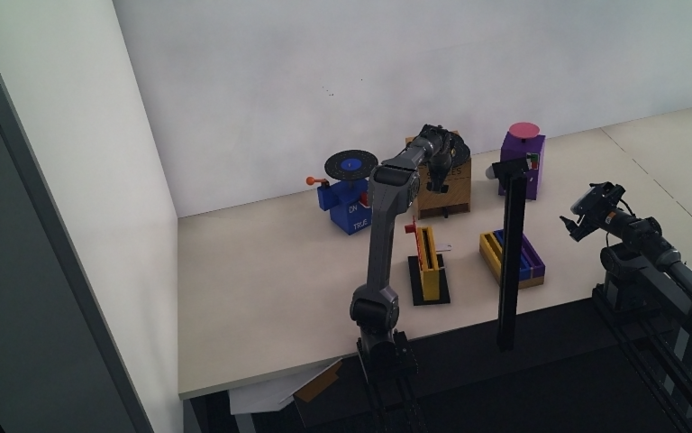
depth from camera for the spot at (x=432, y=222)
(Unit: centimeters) 201
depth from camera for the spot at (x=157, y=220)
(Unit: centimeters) 177
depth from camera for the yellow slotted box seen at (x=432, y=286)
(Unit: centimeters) 172
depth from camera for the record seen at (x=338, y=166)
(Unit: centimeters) 194
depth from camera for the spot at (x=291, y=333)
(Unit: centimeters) 172
